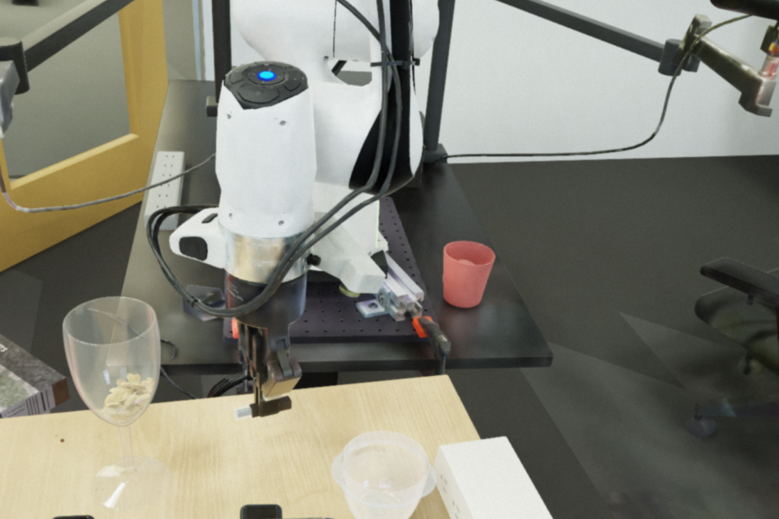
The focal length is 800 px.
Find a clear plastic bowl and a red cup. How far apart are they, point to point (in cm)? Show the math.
Clear plastic bowl: at (392, 481), depth ≈ 84.5 cm
Red cup: at (466, 294), depth ≈ 120.4 cm
Difference across the image ≈ 23.5 cm
Depth difference = 120.4 − 84.5 = 35.9 cm
Straight-line distance = √(difference across the image² + depth difference²) = √(23.5² + 35.9²) = 42.9 cm
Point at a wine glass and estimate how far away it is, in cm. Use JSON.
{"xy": [110, 350], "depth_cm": 68.9}
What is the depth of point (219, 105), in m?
0.667
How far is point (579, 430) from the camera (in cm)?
211.5
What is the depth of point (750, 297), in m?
1.784
